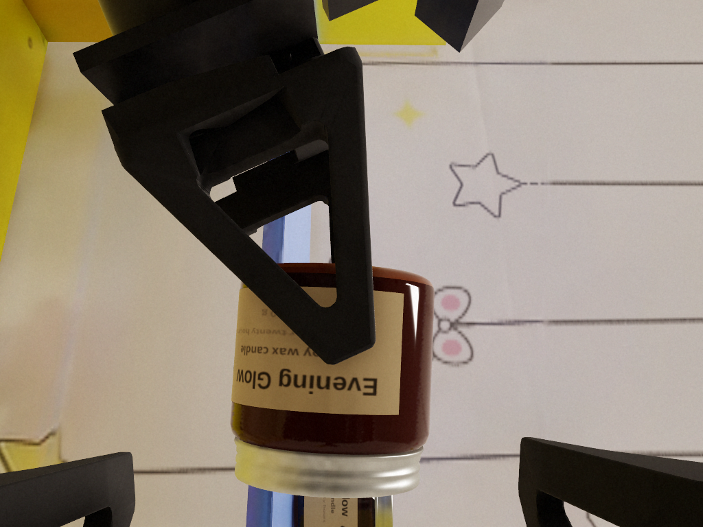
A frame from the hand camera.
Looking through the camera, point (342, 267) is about 18.2 centimetres away.
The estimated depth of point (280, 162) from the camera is 25.9 centimetres.
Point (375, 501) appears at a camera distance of 43.7 centimetres.
